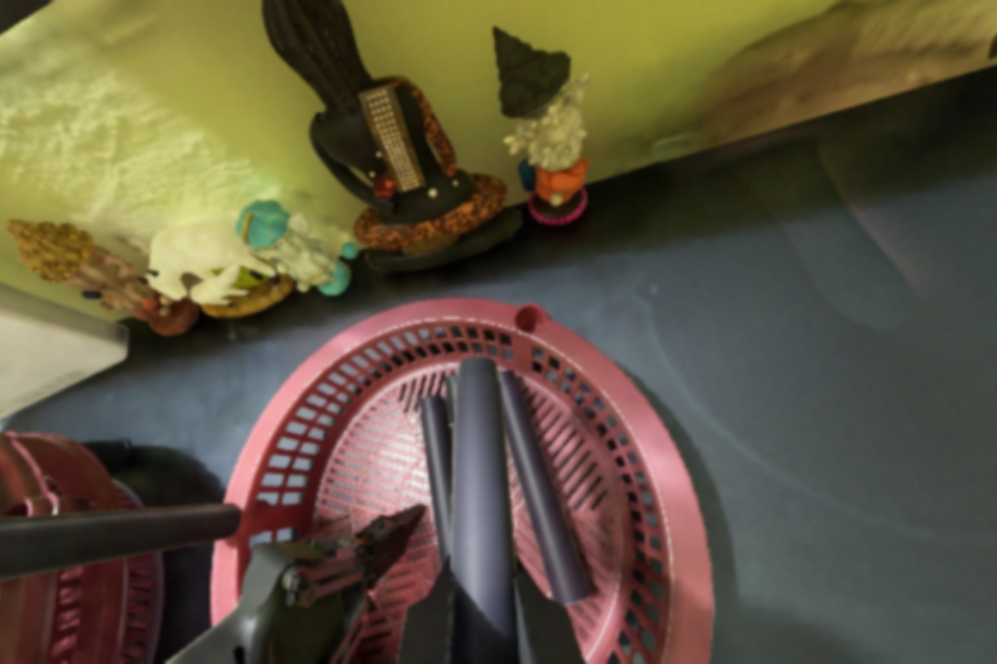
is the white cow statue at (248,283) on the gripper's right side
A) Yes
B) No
B)
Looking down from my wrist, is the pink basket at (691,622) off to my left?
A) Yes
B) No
B)
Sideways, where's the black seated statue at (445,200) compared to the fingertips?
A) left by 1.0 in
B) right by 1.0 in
A)
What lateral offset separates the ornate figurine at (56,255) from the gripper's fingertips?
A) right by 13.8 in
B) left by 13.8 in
B)
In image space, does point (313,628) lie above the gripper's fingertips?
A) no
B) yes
A)
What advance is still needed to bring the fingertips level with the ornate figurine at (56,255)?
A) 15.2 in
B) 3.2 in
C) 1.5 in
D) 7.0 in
D)
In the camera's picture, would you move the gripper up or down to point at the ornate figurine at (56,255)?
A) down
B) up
B)
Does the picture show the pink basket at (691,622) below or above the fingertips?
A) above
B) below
B)
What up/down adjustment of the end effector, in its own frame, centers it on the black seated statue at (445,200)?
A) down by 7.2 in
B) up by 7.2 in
B)
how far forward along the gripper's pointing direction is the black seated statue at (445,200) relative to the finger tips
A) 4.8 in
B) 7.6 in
B)
